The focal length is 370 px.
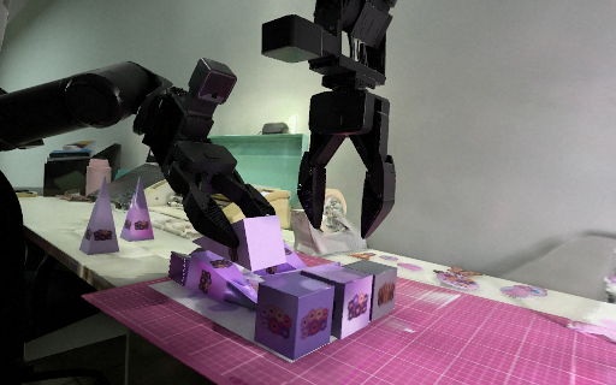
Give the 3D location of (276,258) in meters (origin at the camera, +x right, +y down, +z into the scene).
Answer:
(-0.037, 0.076, 0.423)

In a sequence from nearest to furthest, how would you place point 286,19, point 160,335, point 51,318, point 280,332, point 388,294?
point 286,19
point 280,332
point 160,335
point 388,294
point 51,318

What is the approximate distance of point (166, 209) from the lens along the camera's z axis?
3.827 ft

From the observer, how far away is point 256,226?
410 mm

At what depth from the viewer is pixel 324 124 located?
16.80 inches

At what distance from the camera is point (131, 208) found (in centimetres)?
86.1

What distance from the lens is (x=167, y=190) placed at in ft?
4.107

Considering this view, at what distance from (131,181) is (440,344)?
4.517ft

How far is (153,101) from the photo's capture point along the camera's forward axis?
528 millimetres

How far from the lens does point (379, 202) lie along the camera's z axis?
0.397 m

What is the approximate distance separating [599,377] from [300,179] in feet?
1.250

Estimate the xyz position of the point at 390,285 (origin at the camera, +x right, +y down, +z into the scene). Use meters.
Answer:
(0.111, 0.126, 0.494)

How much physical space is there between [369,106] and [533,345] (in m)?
0.342

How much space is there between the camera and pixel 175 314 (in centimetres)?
45.5

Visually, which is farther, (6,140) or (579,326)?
(6,140)

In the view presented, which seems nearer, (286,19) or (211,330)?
(286,19)

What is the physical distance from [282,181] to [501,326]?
28.45 inches
